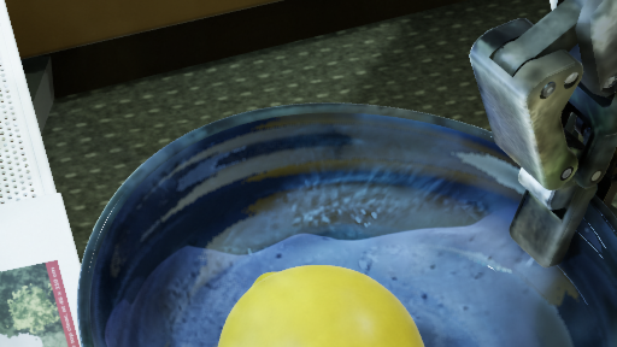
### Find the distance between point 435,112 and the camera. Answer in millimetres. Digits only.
1897

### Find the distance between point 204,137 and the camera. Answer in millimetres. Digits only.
603

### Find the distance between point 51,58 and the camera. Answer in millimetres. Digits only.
1856

